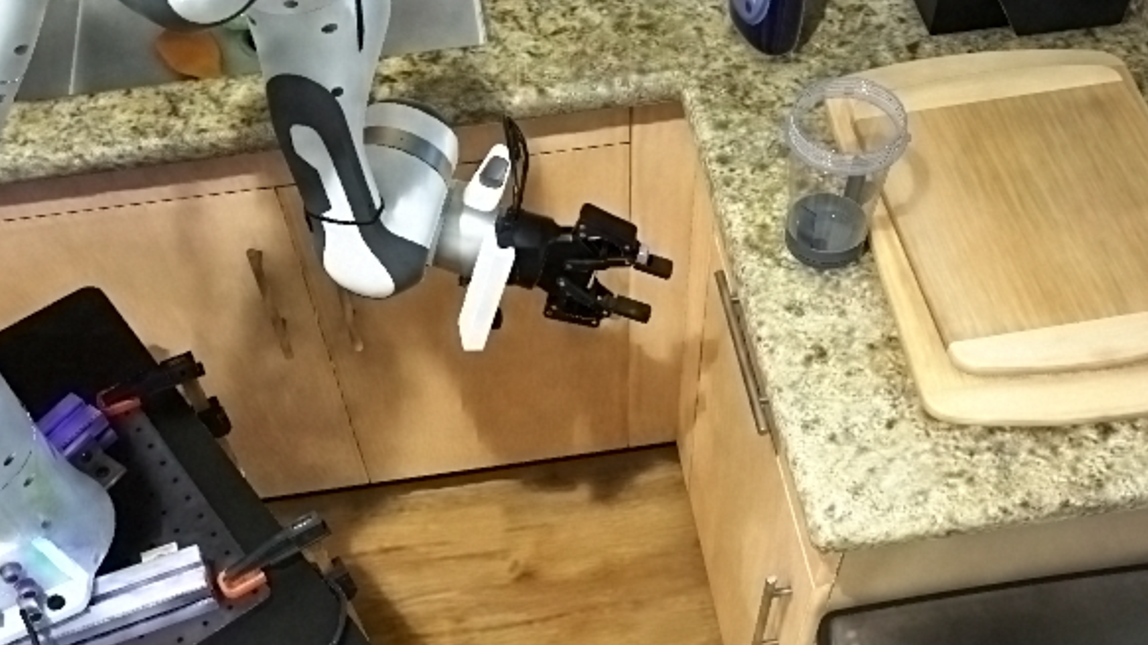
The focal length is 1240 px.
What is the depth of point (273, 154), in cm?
136.0
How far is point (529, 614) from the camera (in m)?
1.923
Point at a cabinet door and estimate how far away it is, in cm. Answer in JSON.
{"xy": [782, 600], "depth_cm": 132.1}
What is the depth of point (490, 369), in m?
1.739
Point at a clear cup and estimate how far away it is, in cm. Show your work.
Location: (827, 121)
Endpoints: (791, 254), (869, 80)
Span in pixels = √((869 − 791)² + (254 − 80)²) = 191 px
True span ≈ 16.9 cm
Distance from the camera = focal length × true span / span in pixels = 1240 × 16.9 / 191 = 109.7 cm
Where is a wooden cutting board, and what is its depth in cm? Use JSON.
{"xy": [1024, 403], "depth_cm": 105.9}
